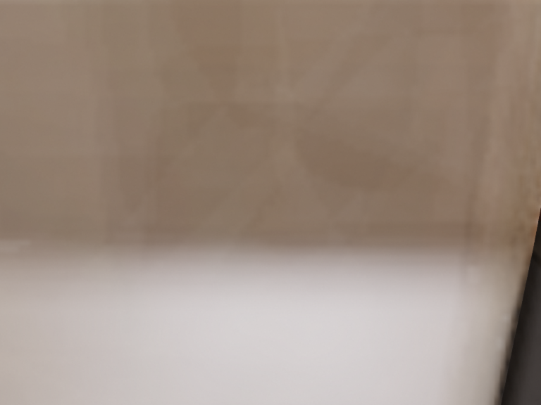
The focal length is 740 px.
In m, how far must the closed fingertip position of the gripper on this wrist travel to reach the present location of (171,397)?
0.015

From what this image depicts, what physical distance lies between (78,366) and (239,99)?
0.071ft

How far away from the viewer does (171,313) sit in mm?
49

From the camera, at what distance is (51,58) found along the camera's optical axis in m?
0.042

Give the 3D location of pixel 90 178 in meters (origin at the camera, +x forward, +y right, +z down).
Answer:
(0.045, -0.011, -0.001)

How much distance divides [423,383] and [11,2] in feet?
0.119

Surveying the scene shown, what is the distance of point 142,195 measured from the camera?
4.5cm

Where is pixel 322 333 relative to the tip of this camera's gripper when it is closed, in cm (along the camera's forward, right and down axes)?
(-1.7, 1.0, -0.2)

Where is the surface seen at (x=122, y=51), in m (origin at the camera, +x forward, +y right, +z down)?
(0.042, -0.008, -0.009)

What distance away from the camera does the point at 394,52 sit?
43 mm

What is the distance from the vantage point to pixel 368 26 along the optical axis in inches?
1.65

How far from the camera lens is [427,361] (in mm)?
51

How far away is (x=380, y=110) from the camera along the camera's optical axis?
0.144 feet

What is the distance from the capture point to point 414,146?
4.5cm

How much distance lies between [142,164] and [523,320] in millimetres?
30

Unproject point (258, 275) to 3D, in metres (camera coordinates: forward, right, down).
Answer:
(0.048, -0.001, 0.005)

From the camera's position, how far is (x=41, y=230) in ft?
0.150
